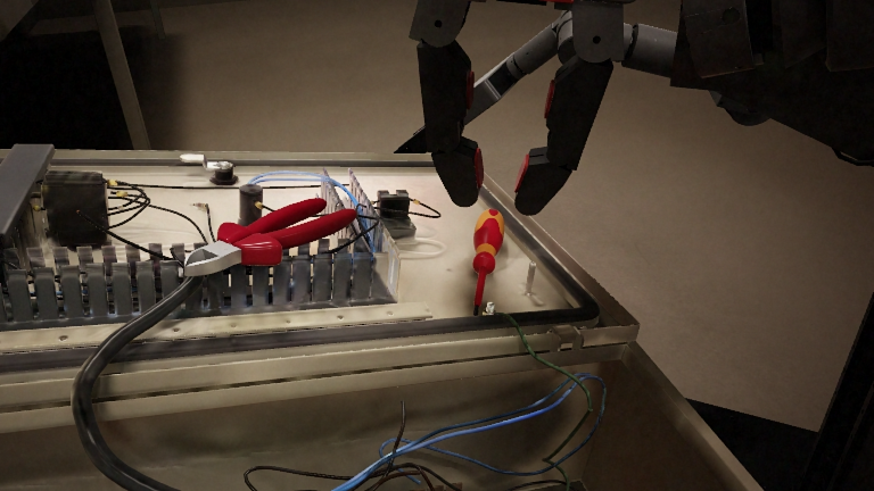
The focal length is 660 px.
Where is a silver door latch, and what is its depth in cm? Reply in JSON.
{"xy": [188, 158], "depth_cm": 67.7}
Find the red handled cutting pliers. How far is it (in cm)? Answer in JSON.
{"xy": [261, 246], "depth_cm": 44.7}
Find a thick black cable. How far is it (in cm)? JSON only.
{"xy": [81, 397], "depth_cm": 36.6}
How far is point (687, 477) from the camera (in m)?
0.474
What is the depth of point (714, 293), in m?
2.171
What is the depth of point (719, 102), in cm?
100.6
